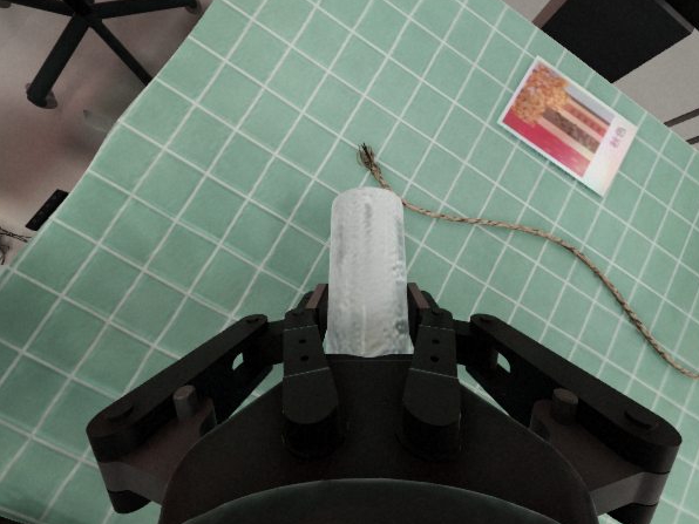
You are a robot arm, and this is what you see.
Between the point at (137, 179) and the point at (259, 361), the lens is nearest to the point at (259, 361).
The point at (110, 274) has a depth from the camera of 0.202 m.
In this image, the depth of the point at (259, 47) is roughly 0.221 m.
Relative to the camera, the point at (228, 110) sits at a depth of 0.216 m.
The photo places the point at (225, 380) at a depth of 0.087 m.
The 3D distance between the point at (259, 47) and the point at (259, 361) comes to 0.265 m.
From the lens, the point at (555, 297) is about 0.249 m away.
The estimated distance from the point at (137, 179) to the point at (225, 380) is 0.208 m.
